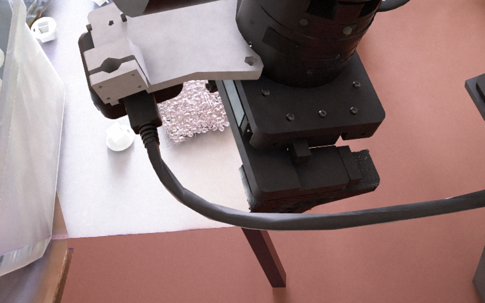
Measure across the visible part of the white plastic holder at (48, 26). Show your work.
True size ≈ 3.0 cm
Edge pixels: (40, 18), (47, 40)
Size in the image = √((47 − 40)² + (40 − 18)²) = 23 px
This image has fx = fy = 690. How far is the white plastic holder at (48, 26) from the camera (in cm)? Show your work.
Depth = focal length × true size / size in the image = 690 × 3.0 / 23 = 90.0 cm
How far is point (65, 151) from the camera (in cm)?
78.2
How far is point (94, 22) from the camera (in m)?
0.319
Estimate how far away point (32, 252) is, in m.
0.692
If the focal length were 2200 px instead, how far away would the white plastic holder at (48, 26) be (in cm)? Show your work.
Depth = focal length × true size / size in the image = 2200 × 3.0 / 23 = 287.0 cm
